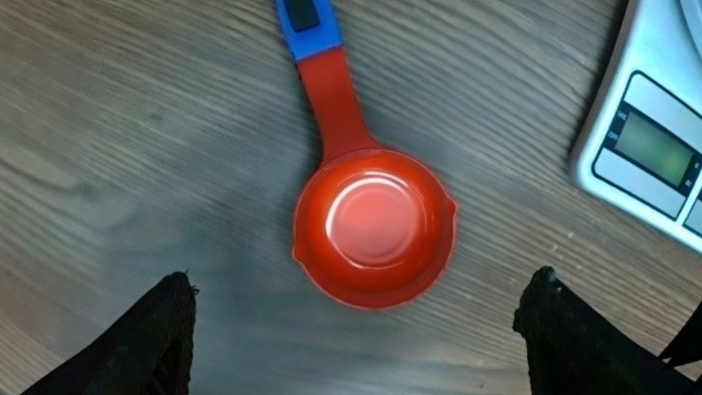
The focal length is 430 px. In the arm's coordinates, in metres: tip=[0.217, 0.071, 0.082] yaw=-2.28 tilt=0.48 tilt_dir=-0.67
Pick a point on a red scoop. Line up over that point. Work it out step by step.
Red scoop: at (387, 222)
Going straight down, the gripper lands at: (356, 214)
Offset right in the image ≈ 0.015 m
Offset up in the image ≈ -0.003 m
Image right, in the arm's axes = (cos(yaw), sin(yaw)) = (cos(-2.28), sin(-2.28)) = (-0.651, -0.759)
Image up, in the arm's axes = (-sin(yaw), cos(yaw)) = (0.759, -0.651)
Move = offset right * image right + offset up * image up = 0.015 * (-0.651, -0.759) + (-0.003) * (0.759, -0.651) = (-0.012, -0.009) m
New position = tip + move = (0.217, 0.071) + (-0.012, -0.009) = (0.205, 0.062) m
Length of the move = sqrt((-0.012)^2 + (-0.009)^2) = 0.015 m
Lined up before moving (within 0.02 m)? 0.015 < 0.02, so yes
